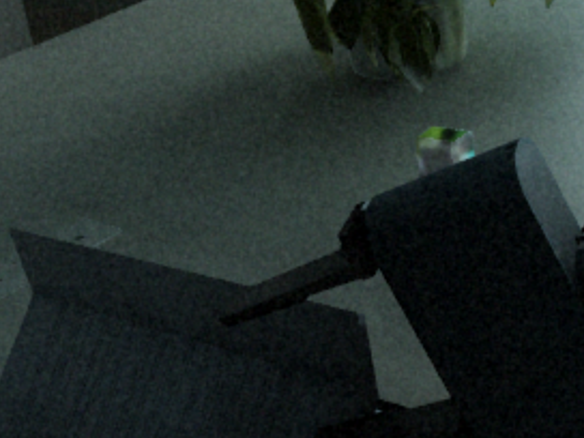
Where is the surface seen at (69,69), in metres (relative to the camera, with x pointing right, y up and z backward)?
(-0.292, 0.196, -1.727)

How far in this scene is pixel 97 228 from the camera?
1.25 meters

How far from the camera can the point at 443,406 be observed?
0.72 meters

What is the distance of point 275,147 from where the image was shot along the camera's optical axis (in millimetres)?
1372

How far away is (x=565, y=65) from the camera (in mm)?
1447

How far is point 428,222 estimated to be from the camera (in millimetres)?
643

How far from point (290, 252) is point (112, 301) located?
11.57 inches

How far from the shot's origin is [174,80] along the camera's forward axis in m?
1.62

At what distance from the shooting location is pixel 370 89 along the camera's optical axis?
58.22 inches

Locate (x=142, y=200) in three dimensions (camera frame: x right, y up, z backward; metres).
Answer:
(-0.147, 0.018, -1.302)

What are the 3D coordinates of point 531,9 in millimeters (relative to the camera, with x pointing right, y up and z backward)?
(286, 252, -1633)

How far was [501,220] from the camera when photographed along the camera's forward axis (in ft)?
2.06

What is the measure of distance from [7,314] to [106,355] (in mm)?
271

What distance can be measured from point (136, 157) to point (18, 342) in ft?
1.63

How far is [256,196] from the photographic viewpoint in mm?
1268
